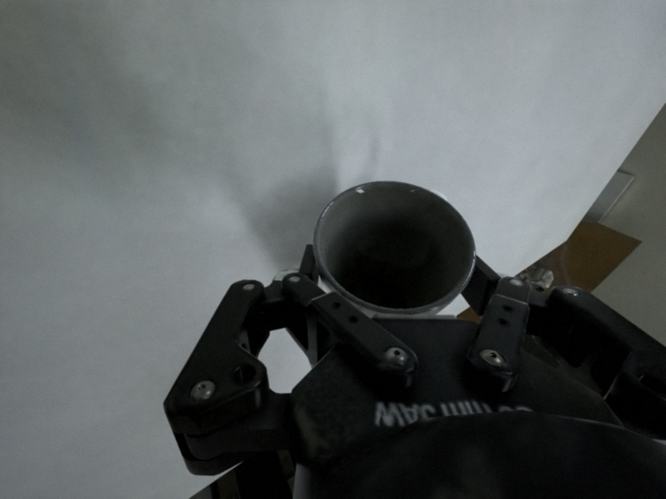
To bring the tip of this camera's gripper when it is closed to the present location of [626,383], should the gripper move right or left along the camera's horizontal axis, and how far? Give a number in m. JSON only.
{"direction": "right", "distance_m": 0.045}

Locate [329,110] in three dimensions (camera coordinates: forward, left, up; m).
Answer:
(0.183, 0.002, 0.096)

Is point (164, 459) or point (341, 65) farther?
point (164, 459)

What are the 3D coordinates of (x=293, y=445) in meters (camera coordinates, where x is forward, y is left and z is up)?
(0.062, 0.009, -0.045)

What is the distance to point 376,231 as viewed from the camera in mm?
197

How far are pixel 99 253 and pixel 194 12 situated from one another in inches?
5.59

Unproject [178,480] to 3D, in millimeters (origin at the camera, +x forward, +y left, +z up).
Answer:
(409, 237, -354)

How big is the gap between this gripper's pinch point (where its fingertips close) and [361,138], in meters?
0.10

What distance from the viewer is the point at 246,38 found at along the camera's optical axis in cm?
13.8

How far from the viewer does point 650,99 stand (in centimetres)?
46.3

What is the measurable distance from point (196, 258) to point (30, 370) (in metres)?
0.13

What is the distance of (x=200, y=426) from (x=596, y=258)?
80.38 inches

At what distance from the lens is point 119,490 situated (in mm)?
339

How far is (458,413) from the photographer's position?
0.208 feet

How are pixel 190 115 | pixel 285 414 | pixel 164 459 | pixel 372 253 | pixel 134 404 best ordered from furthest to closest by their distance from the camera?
pixel 164 459 → pixel 134 404 → pixel 372 253 → pixel 190 115 → pixel 285 414

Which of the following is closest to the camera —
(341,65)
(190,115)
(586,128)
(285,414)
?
(285,414)

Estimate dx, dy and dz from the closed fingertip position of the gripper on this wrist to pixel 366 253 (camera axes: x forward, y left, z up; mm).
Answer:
(49, 4, -1)

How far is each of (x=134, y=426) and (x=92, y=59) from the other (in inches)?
12.95

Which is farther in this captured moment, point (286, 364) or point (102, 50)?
point (286, 364)

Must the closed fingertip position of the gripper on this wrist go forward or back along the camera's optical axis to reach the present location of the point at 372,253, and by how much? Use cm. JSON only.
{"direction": "forward", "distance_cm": 5.0}

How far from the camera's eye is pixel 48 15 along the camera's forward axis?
10.3cm

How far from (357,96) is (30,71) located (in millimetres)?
165

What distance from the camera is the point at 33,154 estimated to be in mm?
124

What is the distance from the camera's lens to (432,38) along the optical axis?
190mm

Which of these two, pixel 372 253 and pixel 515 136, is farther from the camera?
pixel 515 136

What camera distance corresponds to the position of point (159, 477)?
37.2cm

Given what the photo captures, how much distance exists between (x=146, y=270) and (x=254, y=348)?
0.415 ft
